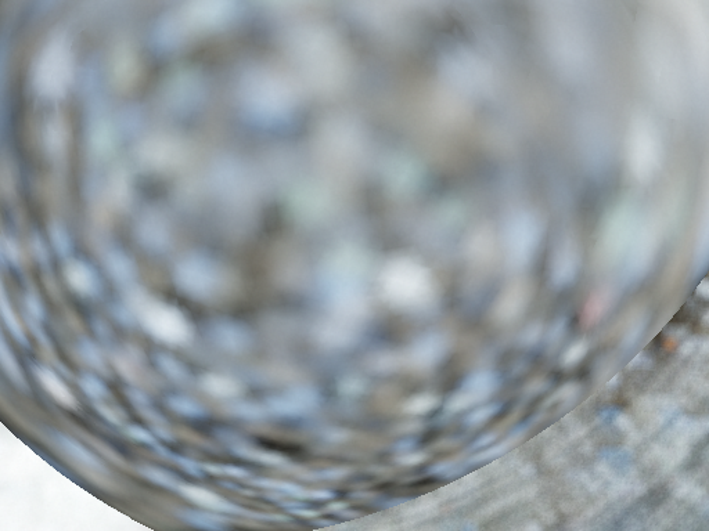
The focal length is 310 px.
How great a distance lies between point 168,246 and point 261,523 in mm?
1601

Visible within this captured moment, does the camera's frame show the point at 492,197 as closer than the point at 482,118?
No

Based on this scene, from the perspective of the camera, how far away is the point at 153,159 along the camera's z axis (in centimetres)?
52.7

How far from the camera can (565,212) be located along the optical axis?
25.53 inches

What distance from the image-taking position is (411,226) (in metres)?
0.635

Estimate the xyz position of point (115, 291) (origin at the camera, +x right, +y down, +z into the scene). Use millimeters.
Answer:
(-611, 66, 637)

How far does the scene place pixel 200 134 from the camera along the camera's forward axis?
0.521m

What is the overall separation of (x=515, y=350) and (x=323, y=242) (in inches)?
25.30

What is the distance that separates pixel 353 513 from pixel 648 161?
1.888 metres

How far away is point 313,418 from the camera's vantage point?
2.812 feet

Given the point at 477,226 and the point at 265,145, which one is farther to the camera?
the point at 477,226

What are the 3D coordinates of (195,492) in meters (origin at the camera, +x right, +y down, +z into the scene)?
(-0.761, 1.093, 1.086)

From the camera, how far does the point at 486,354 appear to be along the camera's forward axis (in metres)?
0.809

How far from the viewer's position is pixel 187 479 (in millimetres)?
1023

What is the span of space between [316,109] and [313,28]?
165 millimetres

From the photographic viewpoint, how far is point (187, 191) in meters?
0.564

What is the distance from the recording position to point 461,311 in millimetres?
737

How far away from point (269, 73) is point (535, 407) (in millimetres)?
1314

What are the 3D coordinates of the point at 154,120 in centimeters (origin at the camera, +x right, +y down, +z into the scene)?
(-40.4, -29.2, 49.5)

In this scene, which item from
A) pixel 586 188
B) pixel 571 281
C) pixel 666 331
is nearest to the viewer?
pixel 586 188

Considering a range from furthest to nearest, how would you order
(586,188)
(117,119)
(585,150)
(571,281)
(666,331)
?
(666,331)
(571,281)
(586,188)
(585,150)
(117,119)

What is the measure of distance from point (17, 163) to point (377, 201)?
3.226ft

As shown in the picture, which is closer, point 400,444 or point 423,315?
point 423,315
